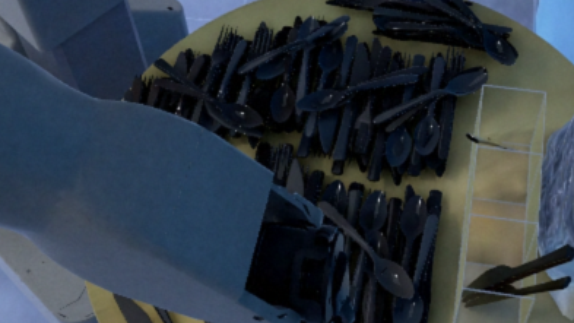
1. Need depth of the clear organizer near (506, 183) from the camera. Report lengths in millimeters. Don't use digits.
Nine hundred eighteen millimetres
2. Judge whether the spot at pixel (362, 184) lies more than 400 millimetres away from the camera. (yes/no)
Yes
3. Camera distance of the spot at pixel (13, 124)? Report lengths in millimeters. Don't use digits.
Five hundred millimetres
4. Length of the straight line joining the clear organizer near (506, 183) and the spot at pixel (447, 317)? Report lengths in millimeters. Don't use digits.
One hundred forty-nine millimetres
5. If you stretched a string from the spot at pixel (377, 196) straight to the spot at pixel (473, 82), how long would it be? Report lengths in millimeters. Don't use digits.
One hundred eighty-one millimetres
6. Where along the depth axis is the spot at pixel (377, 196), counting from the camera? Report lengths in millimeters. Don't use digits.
Nine hundred forty-three millimetres
